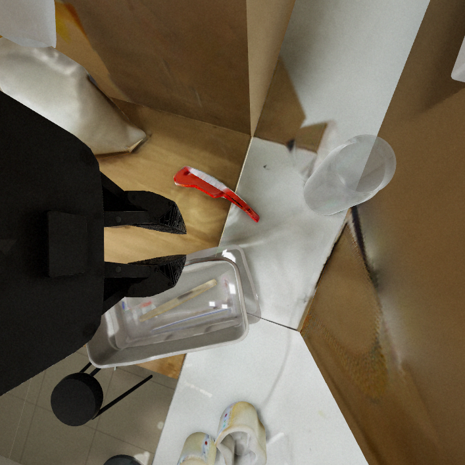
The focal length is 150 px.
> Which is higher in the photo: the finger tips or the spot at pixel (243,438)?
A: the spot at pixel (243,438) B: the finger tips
B
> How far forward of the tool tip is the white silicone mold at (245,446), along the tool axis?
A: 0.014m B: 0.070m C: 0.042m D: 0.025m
B
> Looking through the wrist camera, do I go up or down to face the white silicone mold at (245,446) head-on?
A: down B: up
A
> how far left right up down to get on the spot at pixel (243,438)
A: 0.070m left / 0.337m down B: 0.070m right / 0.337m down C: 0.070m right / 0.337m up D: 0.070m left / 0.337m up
B
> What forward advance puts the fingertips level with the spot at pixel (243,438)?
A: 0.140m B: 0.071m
B
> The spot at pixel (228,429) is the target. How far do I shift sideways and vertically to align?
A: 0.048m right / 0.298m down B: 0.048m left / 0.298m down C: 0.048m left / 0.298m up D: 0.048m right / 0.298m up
A
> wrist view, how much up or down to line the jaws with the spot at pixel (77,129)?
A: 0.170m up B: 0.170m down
A
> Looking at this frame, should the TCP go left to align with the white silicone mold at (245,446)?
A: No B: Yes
A
